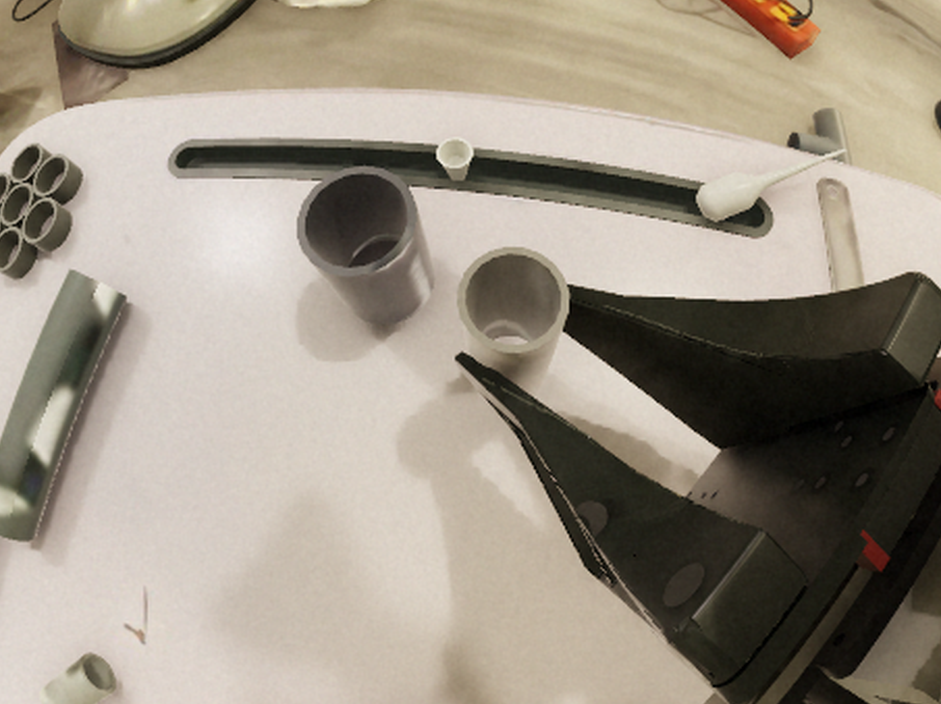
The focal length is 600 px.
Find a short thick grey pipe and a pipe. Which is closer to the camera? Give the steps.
Short thick grey pipe: at (327, 231), depth: about 21.3 cm
Pipe: at (532, 312), depth: about 18.0 cm
Depths: 18.0 < 21.3
Closer: pipe
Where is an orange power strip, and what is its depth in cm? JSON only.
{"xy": [771, 15], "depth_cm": 49.5}
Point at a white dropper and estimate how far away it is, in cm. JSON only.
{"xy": [732, 200], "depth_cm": 22.1}
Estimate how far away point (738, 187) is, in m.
0.219
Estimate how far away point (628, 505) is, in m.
0.109
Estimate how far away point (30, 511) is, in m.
0.226
